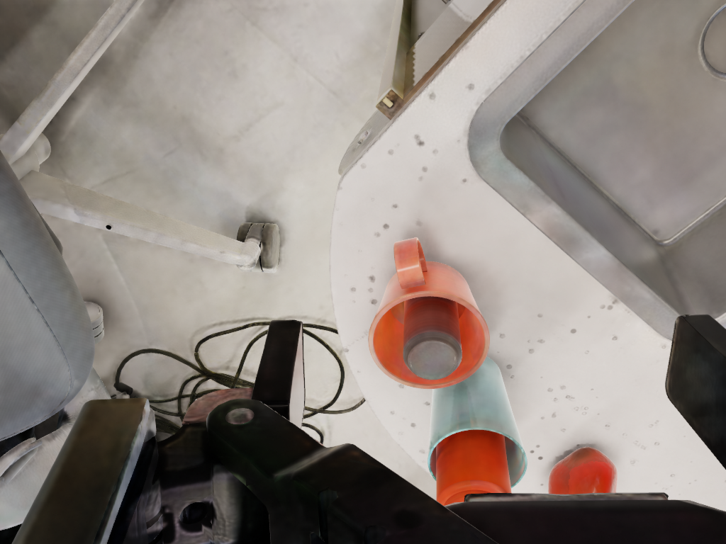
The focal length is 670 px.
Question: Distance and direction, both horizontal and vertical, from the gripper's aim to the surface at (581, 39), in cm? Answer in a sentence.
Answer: Lining the jaws up with the surface at (581, 39) requires a translation of 6.5 centimeters to the right and 5.8 centimeters up.

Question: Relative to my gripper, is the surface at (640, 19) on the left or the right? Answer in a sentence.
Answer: To reach the surface at (640, 19), the hand has to go right.

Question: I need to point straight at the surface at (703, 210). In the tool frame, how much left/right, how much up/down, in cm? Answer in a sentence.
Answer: The in-plane displacement from the gripper axis to the surface at (703, 210) amounts to 17.3 centimeters to the right and 4.2 centimeters down.

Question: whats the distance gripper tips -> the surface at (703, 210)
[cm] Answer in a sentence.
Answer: Measured at the fingertips, my distance to the surface at (703, 210) is 28.9 centimeters.

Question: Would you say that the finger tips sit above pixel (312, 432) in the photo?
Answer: Yes.

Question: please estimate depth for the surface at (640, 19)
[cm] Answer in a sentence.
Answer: The surface at (640, 19) is at a depth of 34.3 centimeters.

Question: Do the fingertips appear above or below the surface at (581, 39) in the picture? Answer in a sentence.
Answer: The fingertips appear below the surface at (581, 39) in the picture.

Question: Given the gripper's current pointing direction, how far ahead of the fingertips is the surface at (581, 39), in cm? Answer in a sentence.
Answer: Along where the gripper points, the separation between its tips and the surface at (581, 39) is 15.1 centimeters.

